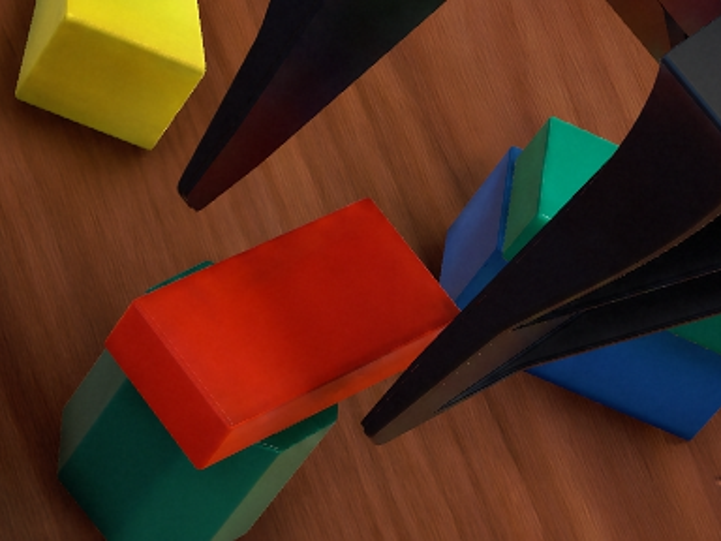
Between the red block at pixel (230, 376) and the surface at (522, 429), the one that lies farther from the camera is the surface at (522, 429).
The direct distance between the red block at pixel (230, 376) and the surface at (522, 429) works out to 11.6 cm.
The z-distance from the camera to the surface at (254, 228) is 70.5 cm.
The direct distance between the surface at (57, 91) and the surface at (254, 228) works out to 4.8 cm.
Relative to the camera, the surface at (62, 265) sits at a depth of 67.7 cm.
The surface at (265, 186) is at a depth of 71.3 cm.
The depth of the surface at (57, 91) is 69.2 cm.
